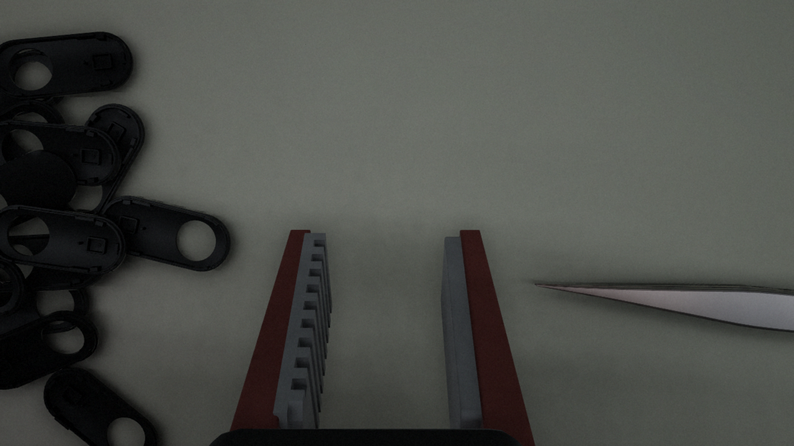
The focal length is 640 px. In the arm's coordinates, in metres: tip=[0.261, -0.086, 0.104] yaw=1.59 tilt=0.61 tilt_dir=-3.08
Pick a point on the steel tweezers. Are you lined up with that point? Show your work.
Steel tweezers: pixel (780, 308)
Spot straight below the gripper: (390, 252)
Gap right in the image ≈ 0.092 m
Gap up in the image ≈ -0.013 m
Image right, in the arm's axes = (cos(yaw), sin(yaw)) = (cos(1.59), sin(1.59)) = (-0.019, 1.000)
Image up, in the arm's axes = (-sin(yaw), cos(yaw)) = (-1.000, -0.019)
Move = gap right × image right + gap up × image up = 0.092 × (-0.019, 1.000) + (-0.013) × (-1.000, -0.019) = (0.011, 0.092) m
Goal = tip + move = (0.261, -0.086) + (0.011, 0.092) = (0.272, 0.006) m
Distance to move = √(0.011² + 0.092²) = 0.093 m
Lined up (within 0.02 m)? 0.093 ≥ 0.02, so no
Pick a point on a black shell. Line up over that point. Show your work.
Black shell: pixel (99, 64)
Spot straight below the gripper: (390, 252)
Gap right in the image ≈ -0.071 m
Gap up in the image ≈ 0.045 m
Image right, in the arm's axes = (cos(yaw), sin(yaw)) = (cos(1.59), sin(1.59)) = (-0.019, 1.000)
Image up, in the arm's axes = (-sin(yaw), cos(yaw)) = (-1.000, -0.019)
Move = gap right × image right + gap up × image up = -0.071 × (-0.019, 1.000) + 0.045 × (-1.000, -0.019) = (-0.044, -0.072) m
Goal = tip + move = (0.261, -0.086) + (-0.044, -0.072) = (0.217, -0.158) m
Distance to move = √((-0.044)² + (-0.072)²) = 0.084 m
Lined up before moving (within 0.02 m)? 0.084 ≥ 0.02, so no
